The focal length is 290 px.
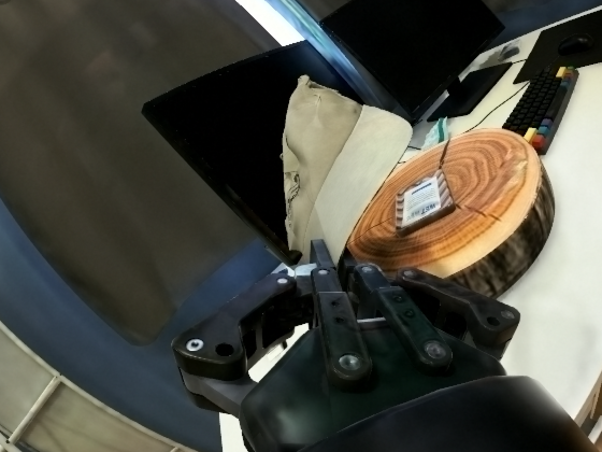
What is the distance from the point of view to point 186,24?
61.7cm

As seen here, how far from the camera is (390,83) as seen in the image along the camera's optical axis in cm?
63.0

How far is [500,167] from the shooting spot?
0.30 meters

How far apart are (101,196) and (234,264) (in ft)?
1.31

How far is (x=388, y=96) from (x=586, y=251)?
0.68 meters

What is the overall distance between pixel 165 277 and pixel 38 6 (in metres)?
0.94

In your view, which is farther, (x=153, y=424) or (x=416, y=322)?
(x=153, y=424)

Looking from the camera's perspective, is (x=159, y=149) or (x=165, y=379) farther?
(x=165, y=379)

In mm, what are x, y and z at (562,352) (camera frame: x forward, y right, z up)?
(155, 214, -102)

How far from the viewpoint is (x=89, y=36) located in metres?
0.54

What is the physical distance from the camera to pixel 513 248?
0.748ft

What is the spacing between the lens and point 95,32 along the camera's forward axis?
0.55 metres

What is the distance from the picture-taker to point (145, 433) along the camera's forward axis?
587mm

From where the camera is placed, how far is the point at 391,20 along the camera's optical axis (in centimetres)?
61.5

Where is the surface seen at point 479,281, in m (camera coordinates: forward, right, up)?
(0.242, 0.172, -0.053)

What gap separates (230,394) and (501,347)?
0.314ft

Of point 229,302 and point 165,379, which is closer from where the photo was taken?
point 229,302

